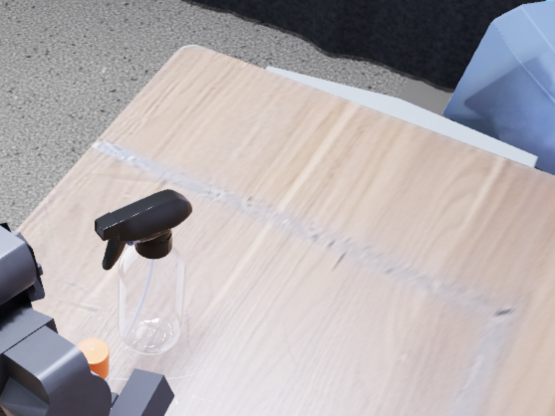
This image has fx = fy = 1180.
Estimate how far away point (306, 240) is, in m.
1.189
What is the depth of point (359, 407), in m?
1.044
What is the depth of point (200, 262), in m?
1.163
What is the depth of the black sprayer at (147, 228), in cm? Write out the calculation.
Actual span ≈ 7.3 cm
Edges: (107, 242), (189, 215)
Span in the image = √((189 - 107)² + (242 - 215)²) = 86 px
Depth = focal length × actual span / span in the image = 1180 × 7.3 / 86 = 100.2 cm
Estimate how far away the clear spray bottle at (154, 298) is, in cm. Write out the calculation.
Actual span ≈ 5.9 cm
Edges: (117, 298), (185, 299)
Span in the image = √((185 - 117)² + (299 - 298)²) = 68 px
Depth = focal length × actual span / span in the image = 1180 × 5.9 / 68 = 102.4 cm
